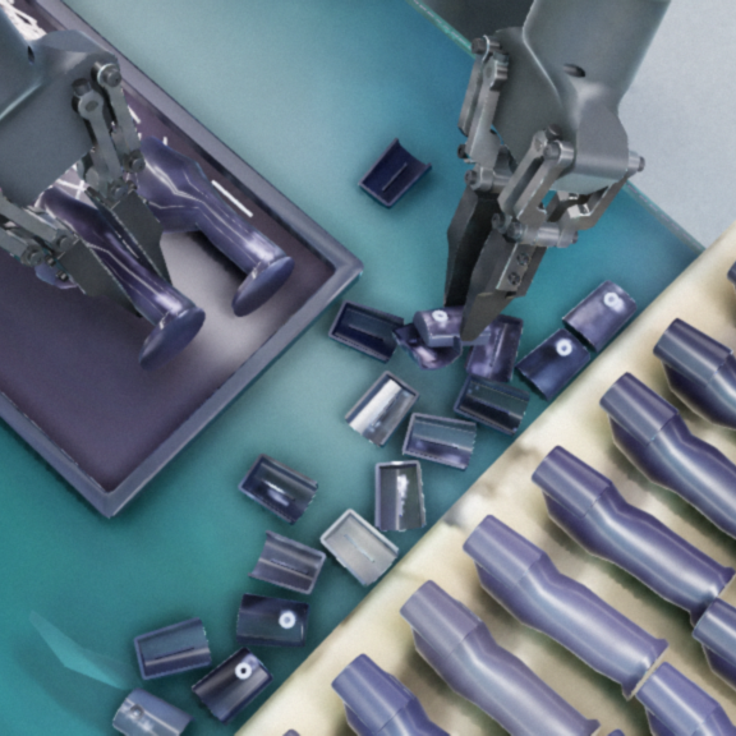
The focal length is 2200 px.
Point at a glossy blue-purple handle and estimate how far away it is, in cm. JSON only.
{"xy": [529, 569], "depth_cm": 88.8}
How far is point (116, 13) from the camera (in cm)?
101.6
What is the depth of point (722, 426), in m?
0.926
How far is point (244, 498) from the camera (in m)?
0.941
